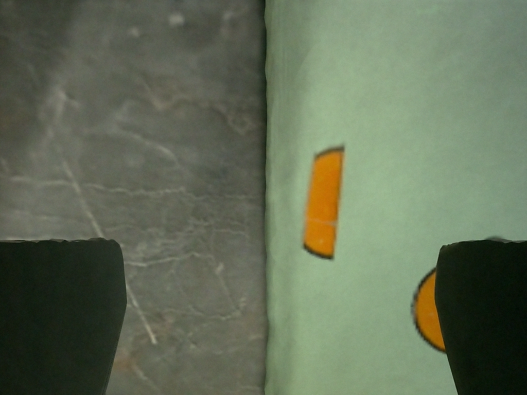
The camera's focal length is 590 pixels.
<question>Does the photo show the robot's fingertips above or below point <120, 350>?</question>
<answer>above</answer>
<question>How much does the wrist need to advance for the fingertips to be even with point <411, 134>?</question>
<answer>8 cm</answer>
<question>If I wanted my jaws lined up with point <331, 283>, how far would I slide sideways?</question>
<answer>2 cm right</answer>
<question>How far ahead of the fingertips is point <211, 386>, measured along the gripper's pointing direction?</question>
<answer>4 cm</answer>
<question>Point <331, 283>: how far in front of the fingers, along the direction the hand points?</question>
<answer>6 cm</answer>
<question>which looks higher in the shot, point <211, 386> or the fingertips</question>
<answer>the fingertips</answer>
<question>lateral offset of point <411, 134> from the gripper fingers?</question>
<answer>4 cm right</answer>
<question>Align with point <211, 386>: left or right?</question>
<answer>left</answer>
